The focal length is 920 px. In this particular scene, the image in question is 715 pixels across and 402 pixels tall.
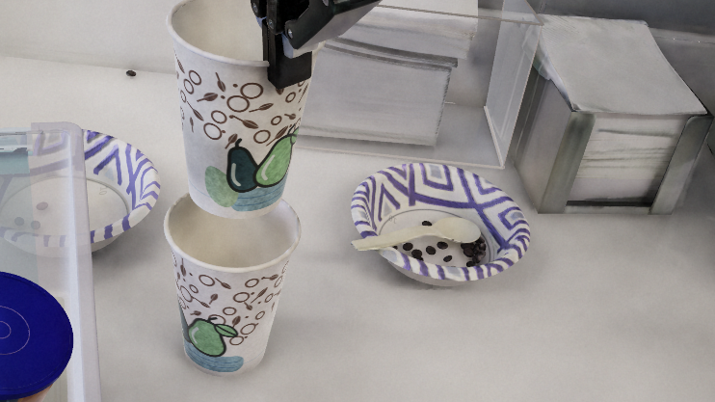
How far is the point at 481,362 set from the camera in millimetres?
690

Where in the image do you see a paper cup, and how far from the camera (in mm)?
[226,330], 608 mm

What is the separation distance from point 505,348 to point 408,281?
0.10 metres

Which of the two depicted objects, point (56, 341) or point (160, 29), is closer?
point (56, 341)

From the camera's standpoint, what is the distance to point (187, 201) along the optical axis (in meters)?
0.62

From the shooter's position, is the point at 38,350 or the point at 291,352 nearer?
the point at 38,350

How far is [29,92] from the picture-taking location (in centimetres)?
89.2

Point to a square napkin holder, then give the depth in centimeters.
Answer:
[546,145], 83.1 centimeters

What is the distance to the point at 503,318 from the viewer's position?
2.400 ft

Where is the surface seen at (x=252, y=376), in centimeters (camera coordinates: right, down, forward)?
(-7.3, 12.3, 64.9)

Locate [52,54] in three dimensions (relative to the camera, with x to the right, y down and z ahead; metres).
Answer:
(-0.309, -0.149, 0.937)

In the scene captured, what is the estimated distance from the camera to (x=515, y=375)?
68.4cm

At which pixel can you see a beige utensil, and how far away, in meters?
(460, 227), 0.806 meters

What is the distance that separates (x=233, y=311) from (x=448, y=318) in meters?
0.20

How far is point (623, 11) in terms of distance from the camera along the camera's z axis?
943 millimetres

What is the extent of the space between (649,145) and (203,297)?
45.0 cm

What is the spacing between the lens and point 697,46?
3.112 feet

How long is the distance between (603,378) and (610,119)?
0.23m

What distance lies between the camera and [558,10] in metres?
0.94

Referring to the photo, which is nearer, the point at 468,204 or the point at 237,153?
the point at 237,153
